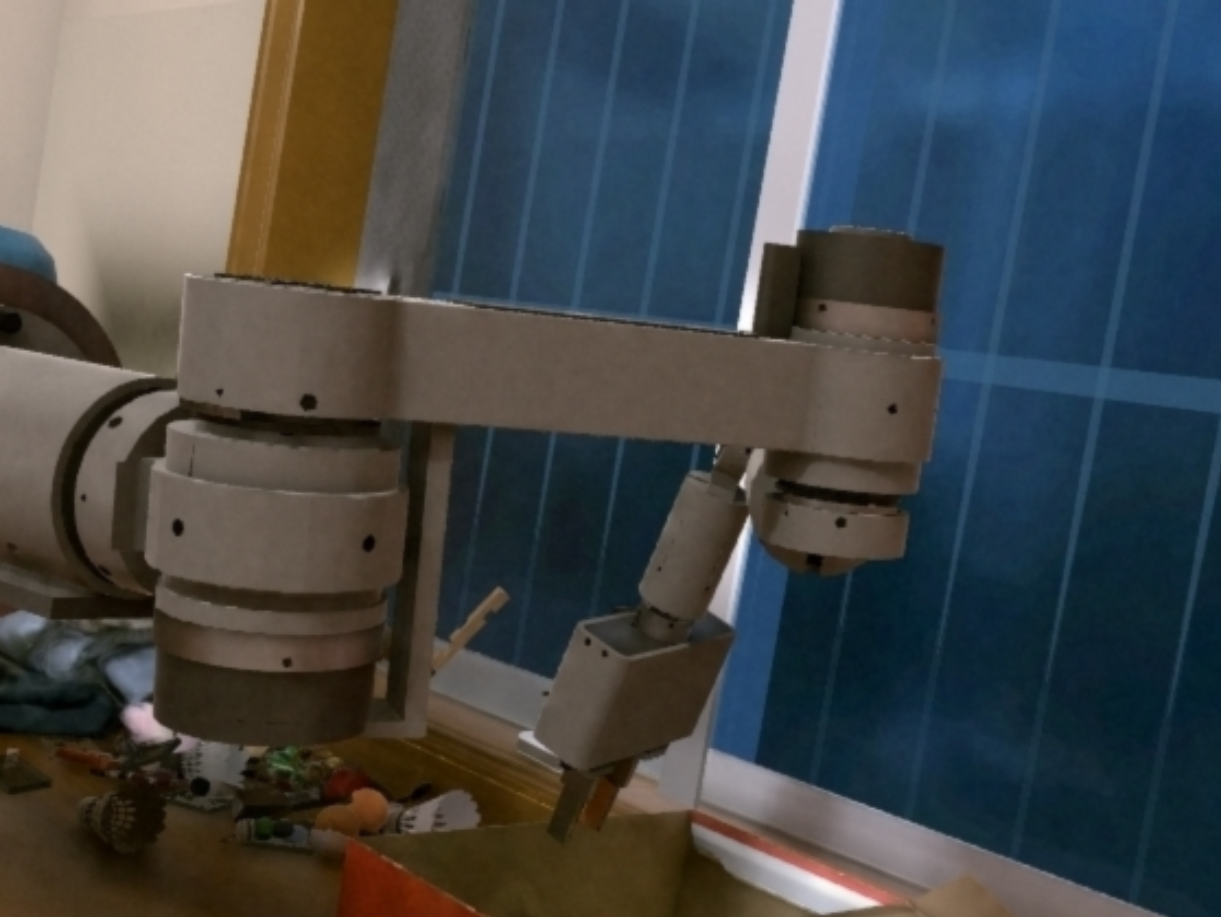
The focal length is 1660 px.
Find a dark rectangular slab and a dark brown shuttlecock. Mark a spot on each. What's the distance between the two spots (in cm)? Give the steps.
Dark rectangular slab: at (20, 780), depth ≈ 144.6 cm
Dark brown shuttlecock: at (92, 815), depth ≈ 132.6 cm
Offset across the image ≈ 10.7 cm
Depth offset = 144.6 − 132.6 = 12.0 cm
Distance = √(offset across the image² + depth offset²) = √(10.7² + 12.0²) = 16.1 cm
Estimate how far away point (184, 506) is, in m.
0.605
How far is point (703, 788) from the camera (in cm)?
140.1
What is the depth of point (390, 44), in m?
1.885
